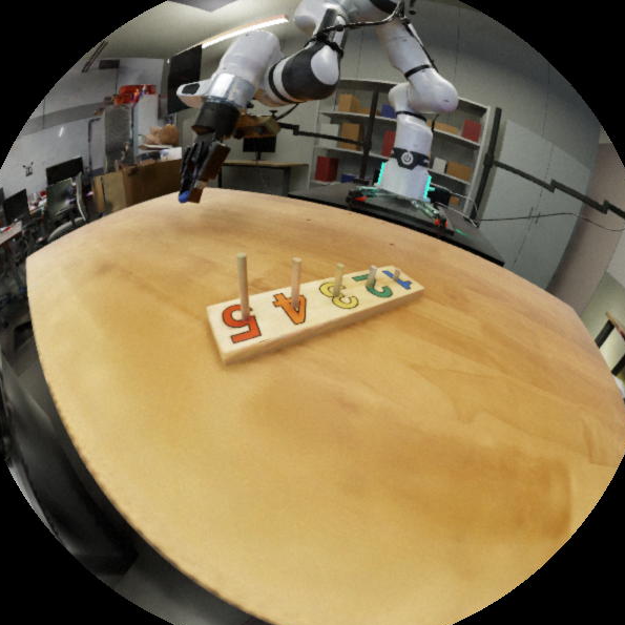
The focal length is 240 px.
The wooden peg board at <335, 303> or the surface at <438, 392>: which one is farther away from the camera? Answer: The wooden peg board at <335, 303> is the farther one.
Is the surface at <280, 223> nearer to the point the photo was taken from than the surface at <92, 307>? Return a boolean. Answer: false
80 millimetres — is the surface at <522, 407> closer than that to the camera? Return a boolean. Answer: false
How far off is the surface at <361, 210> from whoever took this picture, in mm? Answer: It's 542 millimetres away.
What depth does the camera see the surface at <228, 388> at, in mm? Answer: 137 millimetres or so.
